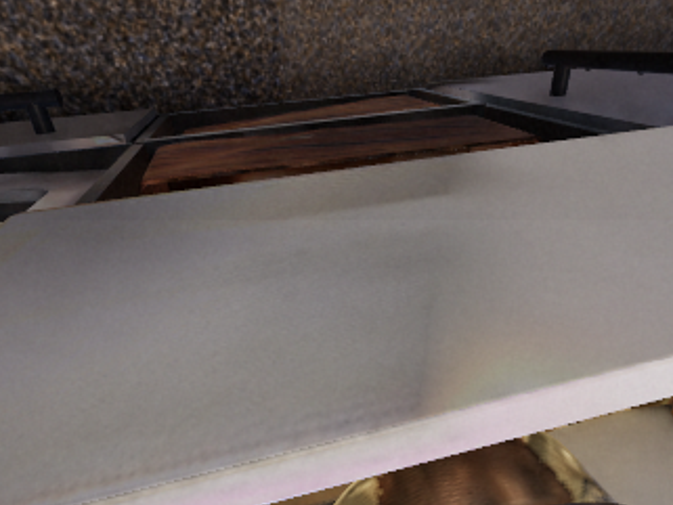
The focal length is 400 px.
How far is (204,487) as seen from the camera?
0.062 metres

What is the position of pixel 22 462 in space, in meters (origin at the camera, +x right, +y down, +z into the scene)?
(-0.050, 0.034, 0.064)

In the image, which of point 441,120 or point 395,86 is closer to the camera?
point 441,120

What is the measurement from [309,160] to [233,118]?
27.4cm

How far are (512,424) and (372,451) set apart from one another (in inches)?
1.07

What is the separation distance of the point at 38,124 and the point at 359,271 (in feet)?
1.275

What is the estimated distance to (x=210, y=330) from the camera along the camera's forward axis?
0.091 m

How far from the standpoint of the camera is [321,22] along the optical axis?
0.498 metres

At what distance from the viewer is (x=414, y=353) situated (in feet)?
0.266

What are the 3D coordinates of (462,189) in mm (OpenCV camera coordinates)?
(50, -25, 161)

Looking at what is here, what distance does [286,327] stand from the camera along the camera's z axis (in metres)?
0.090

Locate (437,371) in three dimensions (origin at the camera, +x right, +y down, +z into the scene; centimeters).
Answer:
(1.9, 2.3, 7.6)

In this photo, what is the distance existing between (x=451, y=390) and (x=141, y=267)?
0.308 ft

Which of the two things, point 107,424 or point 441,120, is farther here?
point 441,120

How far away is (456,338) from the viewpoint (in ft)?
0.277

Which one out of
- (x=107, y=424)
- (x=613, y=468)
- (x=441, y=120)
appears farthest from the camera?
(x=441, y=120)

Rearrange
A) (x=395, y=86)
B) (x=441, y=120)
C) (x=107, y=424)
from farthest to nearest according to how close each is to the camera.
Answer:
(x=395, y=86) → (x=441, y=120) → (x=107, y=424)

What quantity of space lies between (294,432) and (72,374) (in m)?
0.049

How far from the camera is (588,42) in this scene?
59.0cm

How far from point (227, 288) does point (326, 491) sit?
15.4 centimetres

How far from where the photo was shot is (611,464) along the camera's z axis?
226 mm

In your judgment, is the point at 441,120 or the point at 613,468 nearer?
the point at 613,468

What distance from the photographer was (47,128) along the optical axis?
0.362 m
